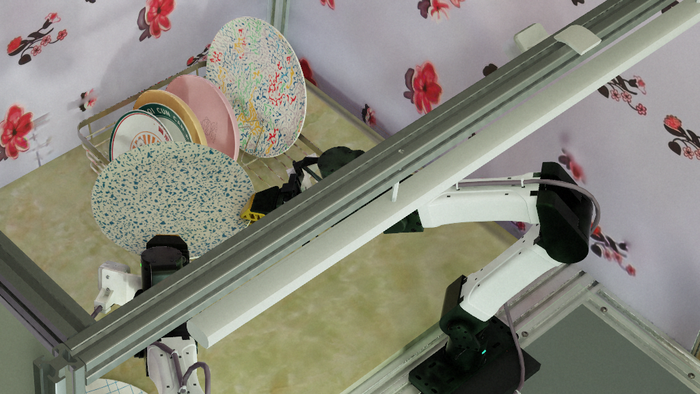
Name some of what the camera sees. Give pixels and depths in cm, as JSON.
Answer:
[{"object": "silver wire dish rack", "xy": [195, 67], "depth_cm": 286.5}]

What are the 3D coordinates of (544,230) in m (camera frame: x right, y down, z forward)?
(0.279, 0.048, 2.278)

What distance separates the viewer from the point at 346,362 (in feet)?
8.426

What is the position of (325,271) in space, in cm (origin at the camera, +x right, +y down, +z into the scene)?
(-4.1, 12.6, 270.1)

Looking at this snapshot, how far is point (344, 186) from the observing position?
1.440 meters

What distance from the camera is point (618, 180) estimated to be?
260.0cm

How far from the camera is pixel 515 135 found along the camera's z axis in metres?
1.610

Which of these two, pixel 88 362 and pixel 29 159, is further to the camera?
pixel 29 159

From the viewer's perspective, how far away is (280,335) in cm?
259.4

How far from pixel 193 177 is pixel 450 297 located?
0.443m

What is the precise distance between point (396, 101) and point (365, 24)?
6.04 inches

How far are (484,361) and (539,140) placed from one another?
0.400 m

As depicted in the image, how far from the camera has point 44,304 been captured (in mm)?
1310

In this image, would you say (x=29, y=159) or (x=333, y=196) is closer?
(x=333, y=196)

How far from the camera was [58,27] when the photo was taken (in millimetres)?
2634

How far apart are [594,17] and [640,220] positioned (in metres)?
1.012

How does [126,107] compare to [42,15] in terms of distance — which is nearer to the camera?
[42,15]

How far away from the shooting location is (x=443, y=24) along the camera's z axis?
8.977 feet
